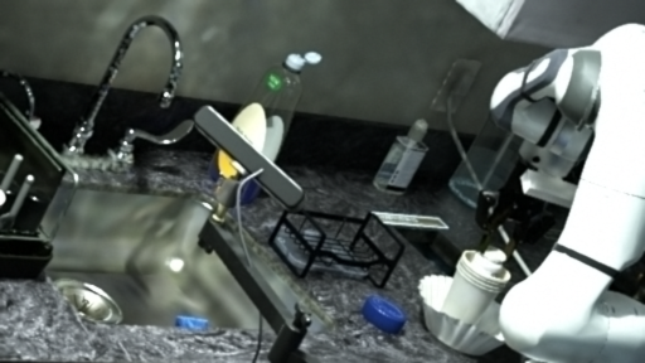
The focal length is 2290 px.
Please report the distance between the lens and the spot at pixel [523, 14]. Give it in m. Reply in plain English.
Answer:
The camera is 3.73 m from the spot at pixel [523, 14].
Where along the depth axis is the small clear bottle at [399, 177], counting from the camera? Give it in m. Reply in plain English.
Answer:
The small clear bottle at [399, 177] sits about 4.20 m away.
i need the depth for the faucet handle at [187, 125]
Give it in m. Reply in plain English.
Answer:
Close to 3.75 m.
Report the depth value at the black wire rack at [309, 257]. Give it in m. Reply in plain English.
Answer:
The camera is 3.69 m from the black wire rack at [309, 257].
In this picture, how far from the camera is the spot at pixel [194, 167]? Give it in m. Reply in plain English.
Answer:
About 3.89 m from the camera.
Find the real distance, not the image one, between the small clear bottle at [399, 177] and the spot at pixel [194, 167]. Give it in m. Reply in plain English.
Answer:
approx 0.47 m
camera to the spot at pixel [393, 132] distance pls
Give it in m. Reply in plain English.
Answer:
Roughly 4.25 m.
